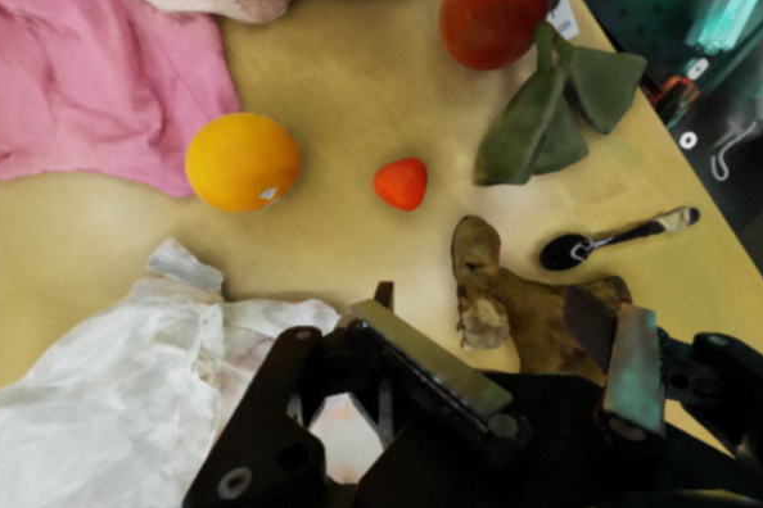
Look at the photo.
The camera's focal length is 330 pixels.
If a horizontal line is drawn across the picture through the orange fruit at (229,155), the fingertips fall below it.
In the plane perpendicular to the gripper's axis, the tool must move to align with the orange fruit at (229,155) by 14.7 centimetres to the left and 6.8 centimetres up.
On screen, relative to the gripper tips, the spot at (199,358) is lower.
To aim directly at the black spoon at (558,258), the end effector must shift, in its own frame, down.
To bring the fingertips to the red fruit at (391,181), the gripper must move 4.9 centimetres to the left, 4.8 centimetres up and 8.9 centimetres forward.
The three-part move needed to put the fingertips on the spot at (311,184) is 12.2 centimetres to the left, 4.2 centimetres up and 12.7 centimetres forward.
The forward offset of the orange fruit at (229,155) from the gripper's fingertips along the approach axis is 5.2 centimetres.
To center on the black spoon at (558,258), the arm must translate right.
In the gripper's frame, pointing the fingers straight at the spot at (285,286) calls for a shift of 15.1 centimetres to the left and 5.2 centimetres down.
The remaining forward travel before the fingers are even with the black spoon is 12.9 centimetres.
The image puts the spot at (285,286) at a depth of 30.1 centimetres.
